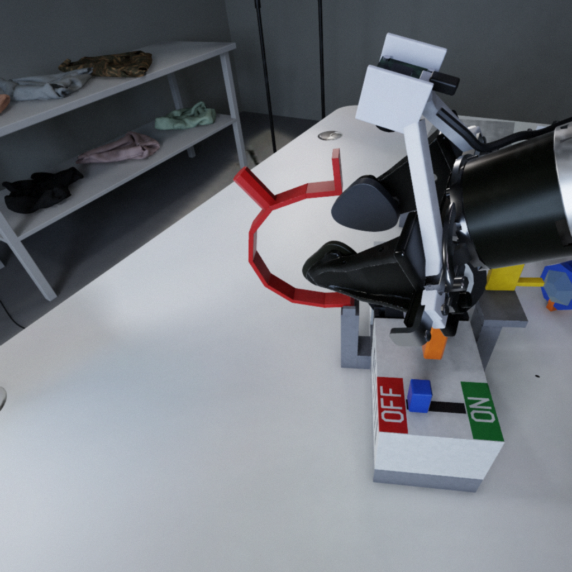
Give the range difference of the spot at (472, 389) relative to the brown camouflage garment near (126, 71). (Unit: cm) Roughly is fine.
-148 cm.
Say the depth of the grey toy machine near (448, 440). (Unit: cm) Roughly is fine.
31 cm.
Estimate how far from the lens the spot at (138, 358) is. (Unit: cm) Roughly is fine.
54 cm.
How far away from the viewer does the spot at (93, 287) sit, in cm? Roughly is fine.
66 cm.
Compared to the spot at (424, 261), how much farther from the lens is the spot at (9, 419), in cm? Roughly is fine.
30 cm.
